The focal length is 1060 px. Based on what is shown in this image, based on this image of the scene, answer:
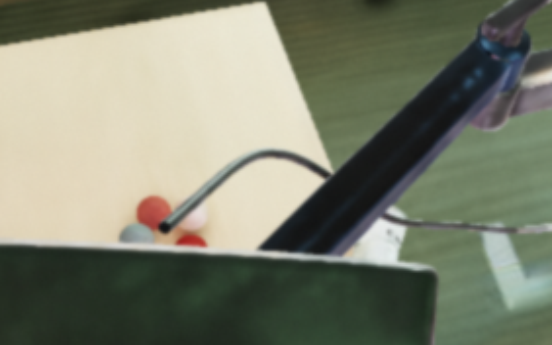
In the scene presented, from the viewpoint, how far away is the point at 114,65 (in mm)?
891

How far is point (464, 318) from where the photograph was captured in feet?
5.379

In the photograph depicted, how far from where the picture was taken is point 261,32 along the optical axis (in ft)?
3.030

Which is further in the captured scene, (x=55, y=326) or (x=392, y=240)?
(x=392, y=240)

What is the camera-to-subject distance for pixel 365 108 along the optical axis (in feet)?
6.112

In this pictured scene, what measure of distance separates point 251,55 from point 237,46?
1.6 cm

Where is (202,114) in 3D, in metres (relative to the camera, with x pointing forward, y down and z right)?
(0.868, -0.047, -0.060)

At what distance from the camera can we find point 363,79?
1.901 metres

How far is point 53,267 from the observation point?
26.2 cm

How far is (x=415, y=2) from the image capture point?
6.623ft

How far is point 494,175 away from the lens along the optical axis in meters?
1.800

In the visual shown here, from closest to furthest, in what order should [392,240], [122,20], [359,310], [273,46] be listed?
[359,310]
[392,240]
[273,46]
[122,20]

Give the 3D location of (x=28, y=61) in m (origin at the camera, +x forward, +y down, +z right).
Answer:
(0.887, -0.091, -0.204)

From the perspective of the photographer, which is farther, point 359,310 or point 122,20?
point 122,20

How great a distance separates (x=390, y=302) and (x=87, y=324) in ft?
0.245

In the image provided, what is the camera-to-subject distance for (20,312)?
0.862ft

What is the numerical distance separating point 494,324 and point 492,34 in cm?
125.7

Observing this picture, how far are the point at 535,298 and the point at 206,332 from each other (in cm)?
148.2

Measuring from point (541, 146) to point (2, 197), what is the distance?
123.5 cm

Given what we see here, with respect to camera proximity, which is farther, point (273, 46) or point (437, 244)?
point (437, 244)

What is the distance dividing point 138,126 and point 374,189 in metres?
0.467

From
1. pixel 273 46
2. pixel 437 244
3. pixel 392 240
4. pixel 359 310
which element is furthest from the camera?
pixel 437 244

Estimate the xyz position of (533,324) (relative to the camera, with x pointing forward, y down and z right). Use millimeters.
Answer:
(1642, 238, 404)
